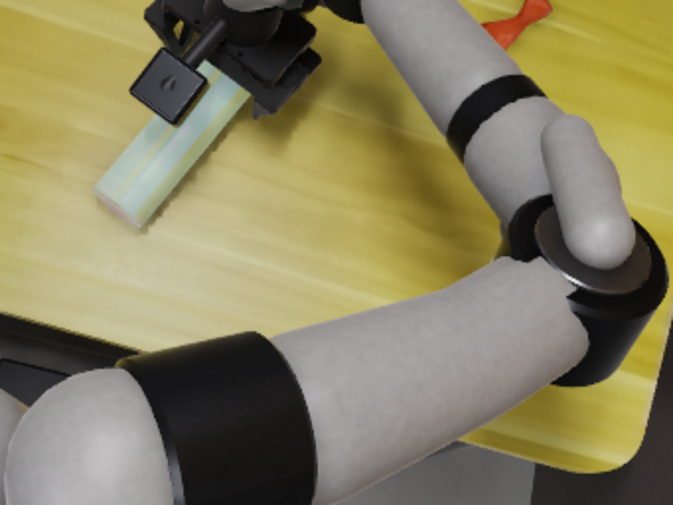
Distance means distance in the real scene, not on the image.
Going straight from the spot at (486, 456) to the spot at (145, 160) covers 0.928 m.
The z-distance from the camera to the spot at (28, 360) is 1.521 m.
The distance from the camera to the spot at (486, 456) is 1.745 m.
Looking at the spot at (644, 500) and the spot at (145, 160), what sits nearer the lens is the spot at (145, 160).
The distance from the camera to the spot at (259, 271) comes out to 1.013 m.
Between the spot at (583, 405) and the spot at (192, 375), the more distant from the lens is the spot at (583, 405).
